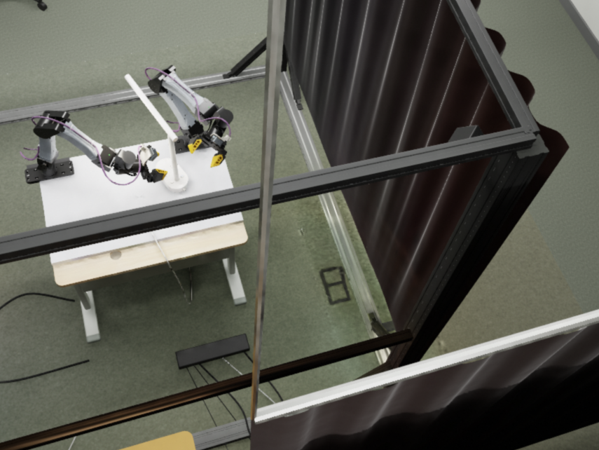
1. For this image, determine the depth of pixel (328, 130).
3.50 metres
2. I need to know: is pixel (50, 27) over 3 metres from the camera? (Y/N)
Y
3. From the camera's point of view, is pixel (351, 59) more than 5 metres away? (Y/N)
N
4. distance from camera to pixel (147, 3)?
4.44 metres
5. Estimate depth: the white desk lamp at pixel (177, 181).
3.01 metres
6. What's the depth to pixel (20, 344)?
3.30 metres
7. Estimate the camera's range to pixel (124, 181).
3.03 metres
